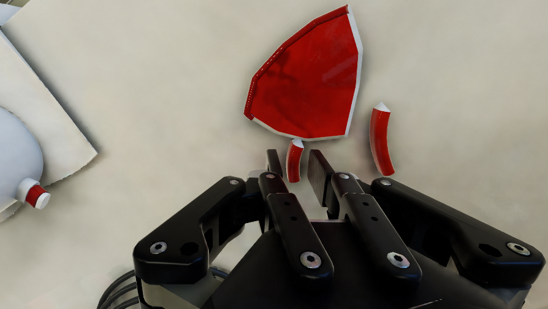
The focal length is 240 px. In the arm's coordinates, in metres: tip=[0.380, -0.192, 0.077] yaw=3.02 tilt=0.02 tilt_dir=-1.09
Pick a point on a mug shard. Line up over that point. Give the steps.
Mug shard: pixel (296, 150)
Going straight down, the gripper lands at: (289, 158)
Offset right in the image ~ 0.004 m
Offset up in the image ~ 0.007 m
Image right, in the arm's axes = (cos(yaw), sin(yaw)) = (cos(3.02), sin(3.02)) = (-0.993, 0.121)
Image up, in the arm's axes = (-sin(yaw), cos(yaw)) = (-0.121, -0.993)
Move = offset right * image right + offset up * image up = 0.004 * (-0.993, 0.121) + 0.007 * (-0.121, -0.993) = (-0.005, -0.006) m
New position = tip + move = (0.380, -0.192) + (-0.005, -0.006) = (0.375, -0.198) m
Distance to move = sqrt((-0.005)**2 + (-0.006)**2) = 0.008 m
Lined up before moving (within 0.02 m)? 0.008 < 0.02, so yes
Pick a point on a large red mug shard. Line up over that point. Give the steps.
Large red mug shard: pixel (321, 81)
Going straight down, the gripper lands at: (289, 158)
Offset right in the image ~ 0.019 m
Offset up in the image ~ 0.055 m
Image right, in the arm's axes = (cos(yaw), sin(yaw)) = (cos(3.02), sin(3.02)) = (-0.993, 0.121)
Image up, in the arm's axes = (-sin(yaw), cos(yaw)) = (-0.121, -0.993)
Move = offset right * image right + offset up * image up = 0.019 * (-0.993, 0.121) + 0.055 * (-0.121, -0.993) = (-0.026, -0.052) m
New position = tip + move = (0.380, -0.192) + (-0.026, -0.052) = (0.354, -0.244) m
Distance to move = sqrt((-0.026)**2 + (-0.052)**2) = 0.058 m
Lined up before moving (within 0.02 m)? 0.058 >= 0.02, so no
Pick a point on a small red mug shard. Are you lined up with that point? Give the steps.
Small red mug shard: pixel (385, 168)
Going straight down, the gripper lands at: (289, 158)
Offset right in the image ~ 0.071 m
Offset up in the image ~ -0.005 m
Image right, in the arm's axes = (cos(yaw), sin(yaw)) = (cos(3.02), sin(3.02)) = (-0.993, 0.121)
Image up, in the arm's axes = (-sin(yaw), cos(yaw)) = (-0.121, -0.993)
Move = offset right * image right + offset up * image up = 0.071 * (-0.993, 0.121) + (-0.005) * (-0.121, -0.993) = (-0.070, 0.014) m
New position = tip + move = (0.380, -0.192) + (-0.070, 0.014) = (0.310, -0.178) m
Distance to move = sqrt((-0.070)**2 + 0.014**2) = 0.071 m
Lined up (within 0.02 m)? 0.071 >= 0.02, so no
